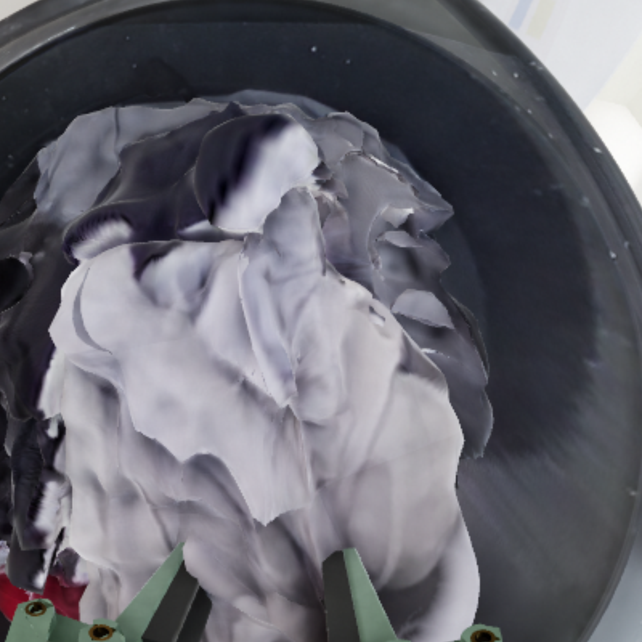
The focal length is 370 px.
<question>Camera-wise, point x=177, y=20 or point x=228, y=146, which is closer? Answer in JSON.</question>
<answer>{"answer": "point x=228, y=146"}</answer>
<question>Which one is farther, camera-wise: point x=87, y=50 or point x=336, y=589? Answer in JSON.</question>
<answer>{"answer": "point x=87, y=50"}</answer>
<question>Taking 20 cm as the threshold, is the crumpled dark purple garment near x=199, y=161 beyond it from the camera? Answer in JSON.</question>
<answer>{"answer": false}</answer>
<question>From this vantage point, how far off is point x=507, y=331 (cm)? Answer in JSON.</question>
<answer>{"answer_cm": 19.0}</answer>
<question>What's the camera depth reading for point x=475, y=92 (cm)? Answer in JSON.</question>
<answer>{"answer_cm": 15.4}</answer>
